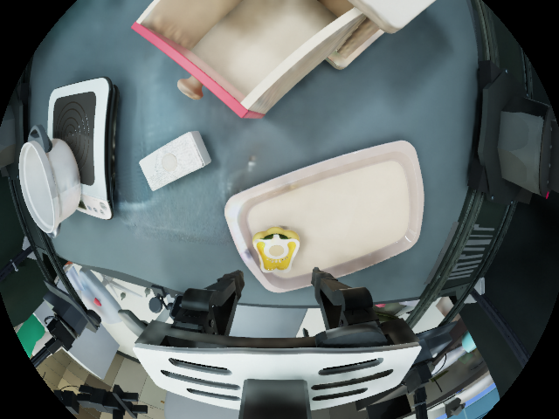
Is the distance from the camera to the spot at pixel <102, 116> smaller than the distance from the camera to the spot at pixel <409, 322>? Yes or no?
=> yes
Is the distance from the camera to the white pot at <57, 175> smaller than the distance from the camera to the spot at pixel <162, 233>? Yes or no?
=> yes
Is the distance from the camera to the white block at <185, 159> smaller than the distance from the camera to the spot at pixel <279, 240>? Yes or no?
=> yes
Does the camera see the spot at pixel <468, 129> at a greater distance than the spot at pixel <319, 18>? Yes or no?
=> yes
